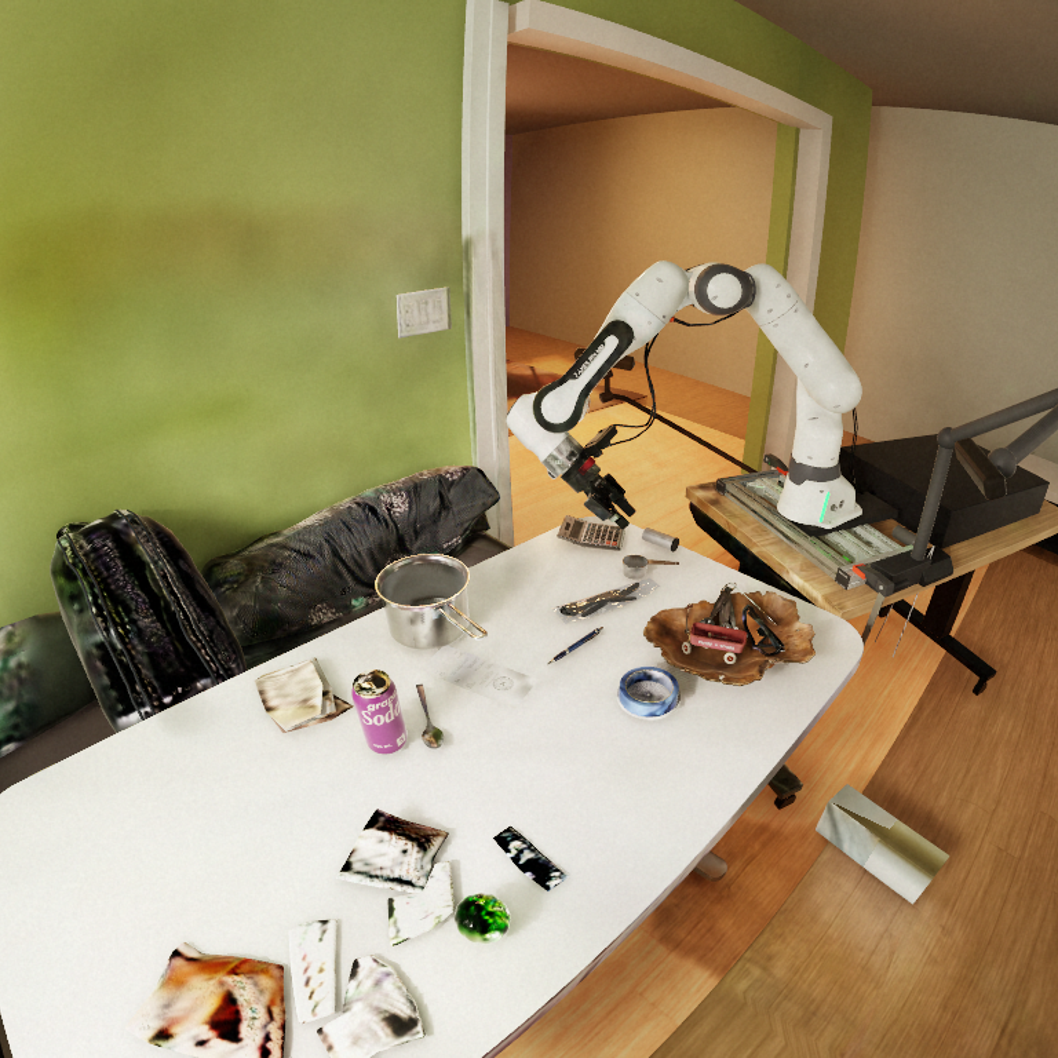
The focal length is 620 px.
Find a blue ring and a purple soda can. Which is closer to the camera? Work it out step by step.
Blue ring: at (627, 699), depth ≈ 93.3 cm
Purple soda can: at (372, 703), depth ≈ 77.7 cm
Compare the depths: 77.7 < 93.3
Answer: purple soda can
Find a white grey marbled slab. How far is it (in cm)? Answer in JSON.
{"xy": [375, 988], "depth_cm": 51.0}
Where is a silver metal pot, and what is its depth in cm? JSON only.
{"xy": [411, 591], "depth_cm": 114.6}
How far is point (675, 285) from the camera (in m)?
1.161
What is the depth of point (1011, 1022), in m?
0.945
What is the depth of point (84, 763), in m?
0.689
